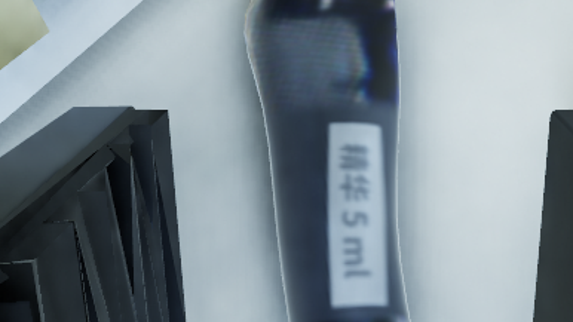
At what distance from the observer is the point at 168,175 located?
8.1 cm

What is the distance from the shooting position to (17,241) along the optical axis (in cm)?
5.1

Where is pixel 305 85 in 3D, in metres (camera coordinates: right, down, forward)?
(0.003, -0.012, 0.125)

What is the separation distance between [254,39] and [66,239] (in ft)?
0.284

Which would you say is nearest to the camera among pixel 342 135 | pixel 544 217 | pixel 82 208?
pixel 82 208

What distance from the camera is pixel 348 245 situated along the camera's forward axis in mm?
109

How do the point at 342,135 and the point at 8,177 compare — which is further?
the point at 342,135

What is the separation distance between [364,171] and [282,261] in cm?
1.8

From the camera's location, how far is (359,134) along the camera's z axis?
0.391 ft

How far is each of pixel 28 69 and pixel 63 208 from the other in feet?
0.255

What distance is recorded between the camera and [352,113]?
0.121 m

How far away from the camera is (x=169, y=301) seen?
0.273 ft

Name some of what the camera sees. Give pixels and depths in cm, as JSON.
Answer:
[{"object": "small dark blue tube", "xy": [333, 110], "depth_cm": 12.1}]

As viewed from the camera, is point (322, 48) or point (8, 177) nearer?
point (8, 177)

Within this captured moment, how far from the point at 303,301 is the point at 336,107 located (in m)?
0.032

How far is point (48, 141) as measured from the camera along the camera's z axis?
69 millimetres

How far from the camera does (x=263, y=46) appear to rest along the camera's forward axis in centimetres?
13.2

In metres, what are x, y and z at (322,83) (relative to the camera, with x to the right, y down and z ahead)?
(0.006, -0.012, 0.125)
